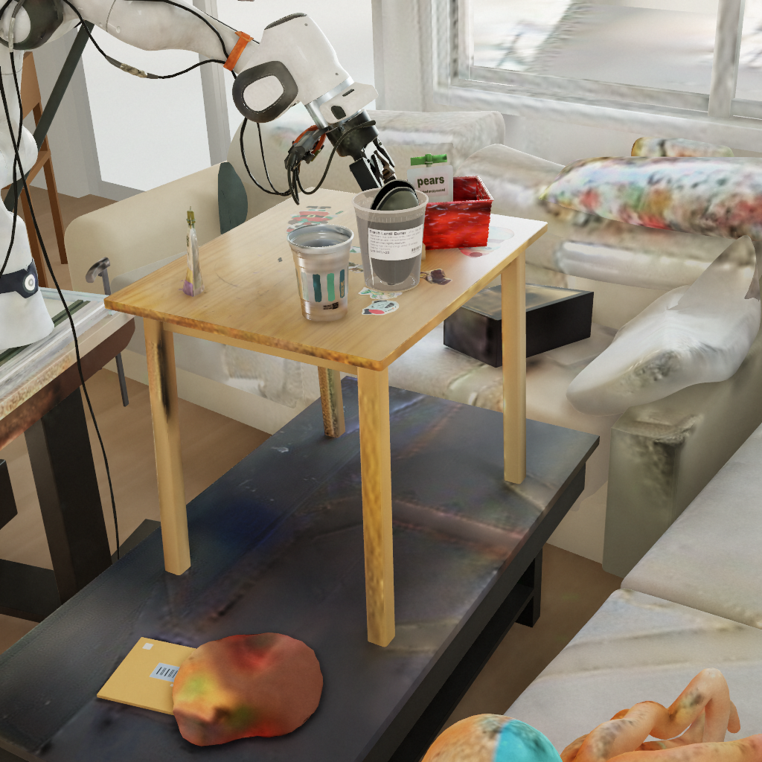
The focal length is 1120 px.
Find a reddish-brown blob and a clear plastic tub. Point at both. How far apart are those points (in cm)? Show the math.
Reddish-brown blob: at (274, 694), depth ≈ 170.7 cm
Clear plastic tub: at (378, 239), depth ≈ 169.4 cm
Offset across the image ≈ 71.0 cm
Depth offset = 170.7 − 169.4 = 1.3 cm
Straight-line distance = √(offset across the image² + depth offset²) = √(71.0² + 1.3²) = 71.0 cm
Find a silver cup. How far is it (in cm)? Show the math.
Position in the image: (318, 251)
Edges: (319, 224), (319, 322)
Apparent size = 322 − 224 = 98 px
Physical size ≈ 14.8 cm
Distance = focal length × physical size / apparent size = 1120 × 14.8 / 98 = 169.1 cm
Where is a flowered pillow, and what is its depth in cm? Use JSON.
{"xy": [653, 181], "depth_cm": 287.6}
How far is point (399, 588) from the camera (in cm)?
194.4
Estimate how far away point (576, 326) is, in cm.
286.8
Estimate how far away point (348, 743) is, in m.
1.635
